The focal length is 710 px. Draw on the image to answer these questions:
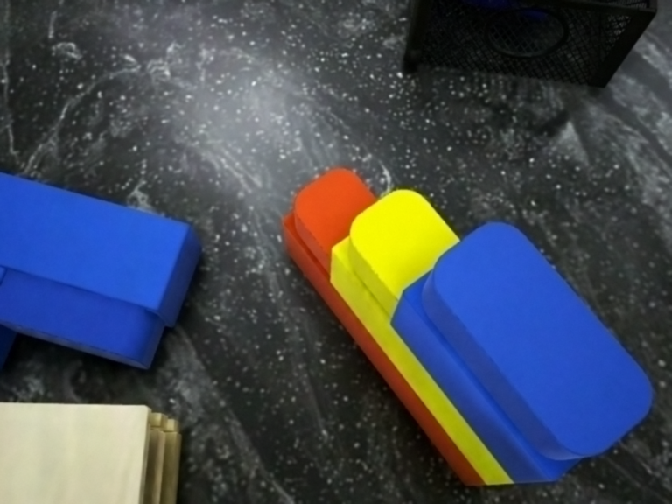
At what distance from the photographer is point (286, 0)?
363mm

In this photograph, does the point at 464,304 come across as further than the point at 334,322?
No

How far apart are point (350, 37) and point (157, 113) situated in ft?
0.34

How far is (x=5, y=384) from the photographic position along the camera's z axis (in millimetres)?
298

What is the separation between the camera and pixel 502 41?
35.8 centimetres

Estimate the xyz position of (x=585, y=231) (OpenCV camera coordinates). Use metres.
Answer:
(0.115, -0.009, 0.325)

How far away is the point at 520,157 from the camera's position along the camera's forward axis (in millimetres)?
337

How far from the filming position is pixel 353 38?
35.7 cm

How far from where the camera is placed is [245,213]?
0.33 meters

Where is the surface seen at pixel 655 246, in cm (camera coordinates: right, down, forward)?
(14.7, -0.3, 32.4)

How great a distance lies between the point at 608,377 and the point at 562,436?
1.9cm

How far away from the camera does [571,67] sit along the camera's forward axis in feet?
1.10

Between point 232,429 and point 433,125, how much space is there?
0.555 feet

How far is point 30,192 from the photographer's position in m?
0.29

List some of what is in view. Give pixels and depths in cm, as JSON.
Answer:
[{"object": "yellow toy brick", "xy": [400, 219], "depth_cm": 22.1}, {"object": "blue toy brick", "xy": [127, 256], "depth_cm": 28.3}]

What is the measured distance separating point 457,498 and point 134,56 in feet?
0.84

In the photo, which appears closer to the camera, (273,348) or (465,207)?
(273,348)

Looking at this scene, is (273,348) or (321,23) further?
(321,23)
